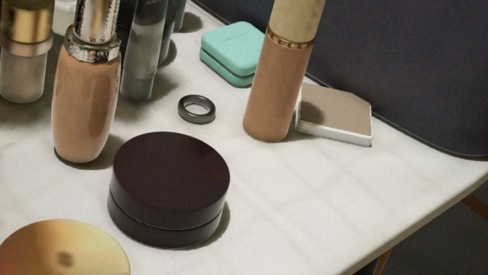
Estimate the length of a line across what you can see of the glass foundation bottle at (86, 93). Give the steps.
Actual size ~ 4.0 cm
Edges: (53, 89), (117, 98)
Size in the image = sqrt((117 - 53)**2 + (98 - 89)**2) = 65 px
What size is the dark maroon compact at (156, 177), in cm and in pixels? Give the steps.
Actual size ~ 7.1 cm
Edges: (111, 170), (227, 190)
Size in the image = sqrt((227 - 111)**2 + (190 - 170)**2) = 118 px
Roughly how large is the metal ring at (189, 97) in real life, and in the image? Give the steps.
Actual size ~ 2.8 cm
Edges: (178, 103), (215, 113)
Size in the image = sqrt((215 - 178)**2 + (113 - 103)**2) = 38 px
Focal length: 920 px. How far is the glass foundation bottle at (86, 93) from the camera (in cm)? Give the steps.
Distance from the camera = focal length * actual size / size in the image = 920 * 4.0 / 65 = 56.6 cm
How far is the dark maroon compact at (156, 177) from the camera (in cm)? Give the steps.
Distance from the camera = focal length * actual size / size in the image = 920 * 7.1 / 118 = 55.4 cm
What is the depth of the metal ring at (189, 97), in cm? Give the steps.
Distance from the camera = focal length * actual size / size in the image = 920 * 2.8 / 38 = 67.8 cm
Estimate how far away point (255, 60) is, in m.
0.710
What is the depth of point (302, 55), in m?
0.626
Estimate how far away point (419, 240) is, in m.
1.226
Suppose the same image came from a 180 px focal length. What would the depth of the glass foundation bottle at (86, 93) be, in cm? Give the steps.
Distance from the camera = focal length * actual size / size in the image = 180 * 4.0 / 65 = 11.1 cm
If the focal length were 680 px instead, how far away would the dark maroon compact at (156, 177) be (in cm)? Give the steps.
Distance from the camera = focal length * actual size / size in the image = 680 * 7.1 / 118 = 40.9 cm
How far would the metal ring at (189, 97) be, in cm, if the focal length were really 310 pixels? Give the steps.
Distance from the camera = focal length * actual size / size in the image = 310 * 2.8 / 38 = 22.8 cm
